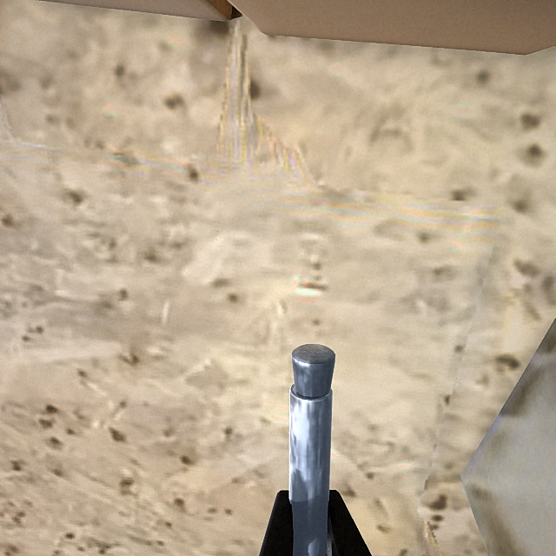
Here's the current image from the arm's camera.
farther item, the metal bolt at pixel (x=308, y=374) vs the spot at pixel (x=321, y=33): spot at pixel (x=321, y=33)
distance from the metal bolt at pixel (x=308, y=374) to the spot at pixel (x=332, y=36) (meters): 0.14
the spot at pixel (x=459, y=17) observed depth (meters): 0.12
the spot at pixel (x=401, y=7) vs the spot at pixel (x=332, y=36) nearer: spot at pixel (x=401, y=7)
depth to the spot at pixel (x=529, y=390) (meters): 0.21
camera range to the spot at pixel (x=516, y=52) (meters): 0.18
